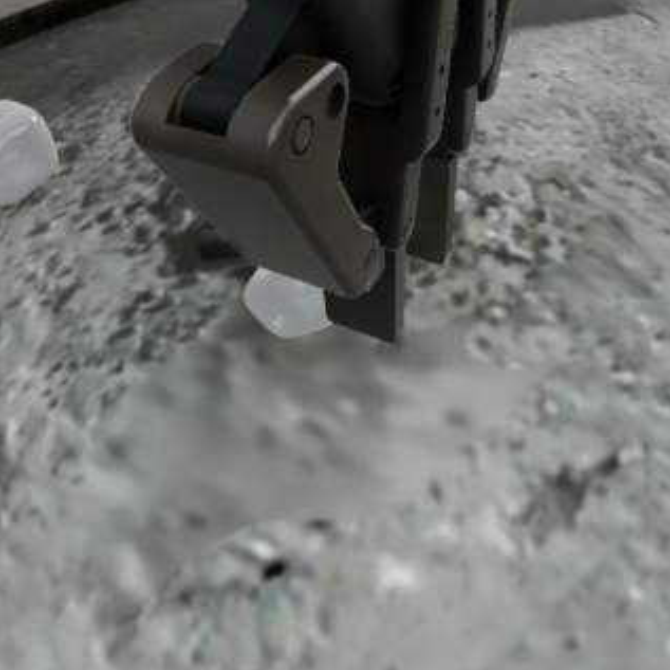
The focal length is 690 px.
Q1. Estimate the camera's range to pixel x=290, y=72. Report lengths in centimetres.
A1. Roughly 9.5 centimeters from the viewpoint.

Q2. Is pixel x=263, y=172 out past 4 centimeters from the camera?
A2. Yes.

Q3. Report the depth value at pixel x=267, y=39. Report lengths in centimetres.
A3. Close to 9.6 centimeters.

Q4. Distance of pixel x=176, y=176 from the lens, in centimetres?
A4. Around 10.8 centimeters.

